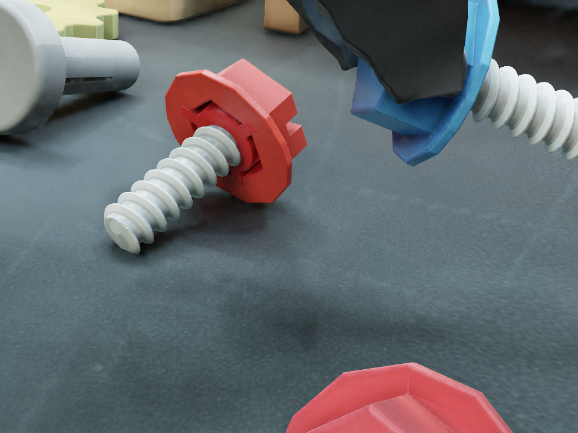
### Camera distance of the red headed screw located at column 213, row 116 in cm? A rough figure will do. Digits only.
24

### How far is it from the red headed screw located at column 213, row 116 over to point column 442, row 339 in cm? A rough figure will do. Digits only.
7

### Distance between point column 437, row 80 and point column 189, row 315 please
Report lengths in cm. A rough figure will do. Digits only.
7

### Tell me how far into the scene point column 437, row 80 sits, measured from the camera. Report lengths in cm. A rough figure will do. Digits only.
18

